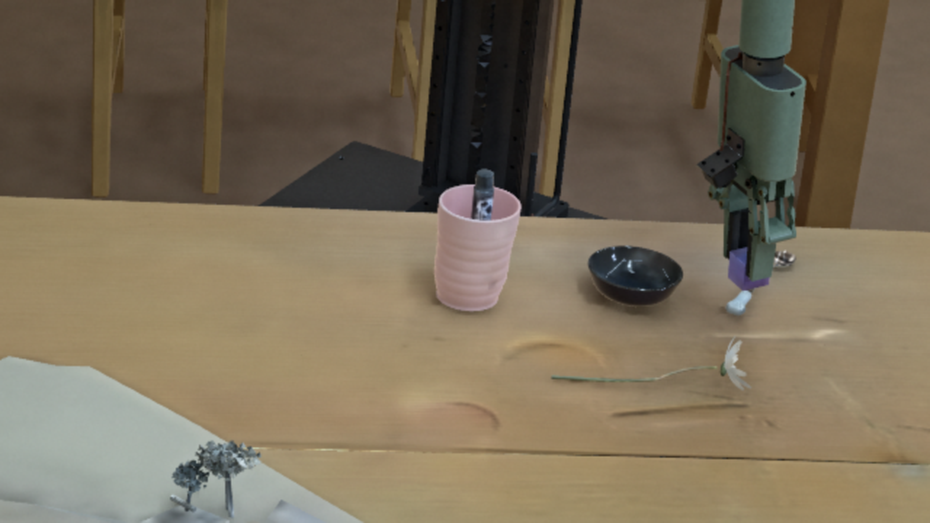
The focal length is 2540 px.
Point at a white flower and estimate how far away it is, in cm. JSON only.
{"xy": [725, 365], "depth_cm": 229.4}
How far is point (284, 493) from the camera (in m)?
2.101
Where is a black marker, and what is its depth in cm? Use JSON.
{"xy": [481, 188], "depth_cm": 236.6}
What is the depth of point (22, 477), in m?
2.089
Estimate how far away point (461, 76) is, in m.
3.286
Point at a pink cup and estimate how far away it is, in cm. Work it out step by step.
Pixel: (467, 282)
Opposite edges: (437, 243), (509, 252)
Span in pixels = sqrt((509 - 437)**2 + (252 - 243)**2) = 73 px
True span ~ 6.8 cm
Distance = focal length * true span / span in pixels = 2540 * 6.8 / 73 = 236.6 cm
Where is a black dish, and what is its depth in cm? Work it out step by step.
Pixel: (622, 273)
Opposite edges: (591, 276), (682, 276)
Span in pixels = 682 - 591 = 91 px
True span ~ 9.0 cm
Distance = focal length * true span / span in pixels = 2540 * 9.0 / 91 = 251.2 cm
